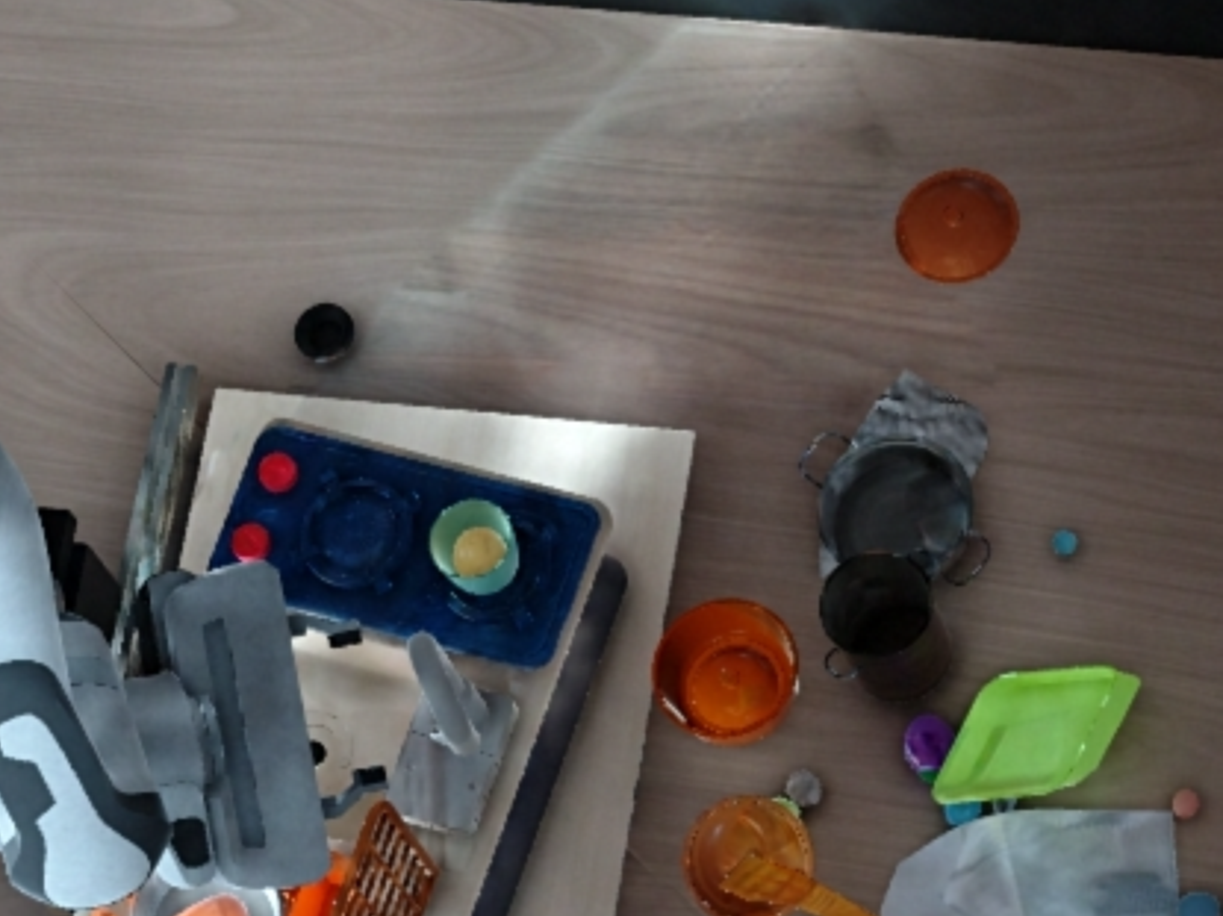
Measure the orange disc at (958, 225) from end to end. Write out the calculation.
Actual size ≈ 8.0 cm
Opposite edges: (896, 225), (1019, 225)
Apparent size = 1019 - 896 = 123 px
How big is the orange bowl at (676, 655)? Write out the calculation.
Actual size ≈ 9.5 cm
Opposite edges: (651, 671), (797, 671)
Apparent size = 797 - 651 = 146 px
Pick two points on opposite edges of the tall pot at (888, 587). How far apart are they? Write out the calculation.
Actual size ≈ 7.6 cm
Opposite edges: (828, 633), (942, 619)
Apparent size = √((942 - 828)² + (633 - 619)²) = 115 px
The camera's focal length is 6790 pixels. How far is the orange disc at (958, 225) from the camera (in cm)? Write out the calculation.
Depth = focal length · actual size / apparent size = 6790 · 8.0 / 123 = 441.6 cm
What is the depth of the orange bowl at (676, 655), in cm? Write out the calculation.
Depth = focal length · actual size / apparent size = 6790 · 9.5 / 146 = 441.8 cm
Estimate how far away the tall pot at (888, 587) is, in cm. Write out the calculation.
Depth = focal length · actual size / apparent size = 6790 · 7.6 / 115 = 448.7 cm
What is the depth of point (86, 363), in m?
4.530
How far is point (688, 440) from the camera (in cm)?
439.1
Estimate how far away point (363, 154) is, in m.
4.534
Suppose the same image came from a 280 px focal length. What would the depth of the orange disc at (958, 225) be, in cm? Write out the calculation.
Depth = focal length · actual size / apparent size = 280 · 8.0 / 123 = 18.2 cm
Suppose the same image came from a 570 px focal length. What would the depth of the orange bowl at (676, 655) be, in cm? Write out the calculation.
Depth = focal length · actual size / apparent size = 570 · 9.5 / 146 = 37.1 cm
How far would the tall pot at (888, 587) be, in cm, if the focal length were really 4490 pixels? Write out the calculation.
Depth = focal length · actual size / apparent size = 4490 · 7.6 / 115 = 296.7 cm
